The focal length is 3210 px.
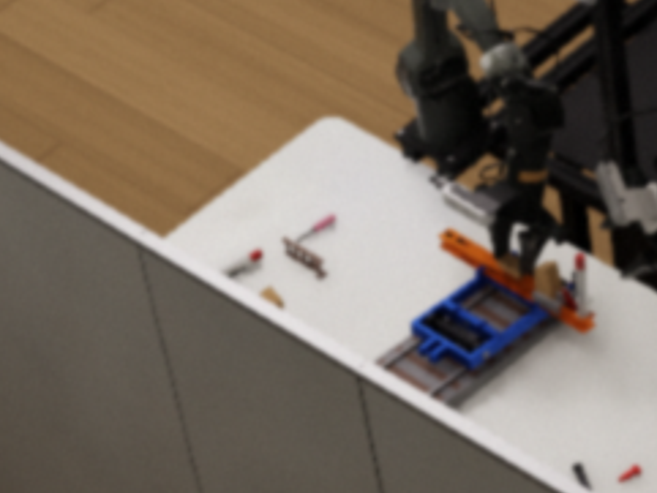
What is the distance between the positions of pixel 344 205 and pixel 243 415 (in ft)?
2.123

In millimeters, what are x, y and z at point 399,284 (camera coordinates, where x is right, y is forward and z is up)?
(102, 4640, -55)

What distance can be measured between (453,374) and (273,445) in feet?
1.156

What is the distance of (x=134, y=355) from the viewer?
435.9cm

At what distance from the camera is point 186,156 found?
6084mm

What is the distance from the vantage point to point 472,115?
4785mm

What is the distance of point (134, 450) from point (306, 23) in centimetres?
193.5

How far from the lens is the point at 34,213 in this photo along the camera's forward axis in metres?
4.331

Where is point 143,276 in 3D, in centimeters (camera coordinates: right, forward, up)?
(-24.3, 419.4, -3.9)

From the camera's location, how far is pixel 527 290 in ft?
14.738

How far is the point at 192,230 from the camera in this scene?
4792mm

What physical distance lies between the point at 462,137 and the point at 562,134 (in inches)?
6.13

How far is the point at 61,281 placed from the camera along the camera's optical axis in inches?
173.09

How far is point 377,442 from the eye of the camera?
3980 millimetres

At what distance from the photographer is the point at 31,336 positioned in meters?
4.586

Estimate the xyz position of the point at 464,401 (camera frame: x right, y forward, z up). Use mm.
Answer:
(188, 4445, -215)

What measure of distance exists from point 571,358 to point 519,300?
0.371 feet

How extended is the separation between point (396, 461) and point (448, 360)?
522 mm
